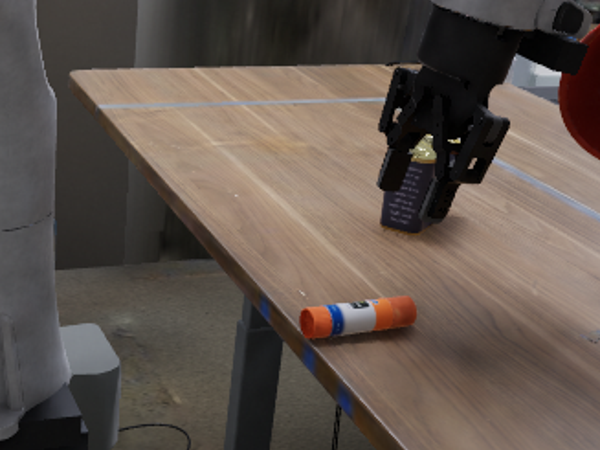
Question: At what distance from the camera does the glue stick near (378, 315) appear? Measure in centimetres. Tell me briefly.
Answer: About 98 cm from the camera.

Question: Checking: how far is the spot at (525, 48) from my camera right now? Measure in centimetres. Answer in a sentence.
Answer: I'd estimate 96 cm.

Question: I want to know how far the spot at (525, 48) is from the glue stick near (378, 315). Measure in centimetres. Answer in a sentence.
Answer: It comes to 25 cm.

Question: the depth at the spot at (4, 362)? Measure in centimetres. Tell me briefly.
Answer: About 73 cm from the camera.

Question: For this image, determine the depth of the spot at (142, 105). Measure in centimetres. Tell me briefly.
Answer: Depth: 160 cm.

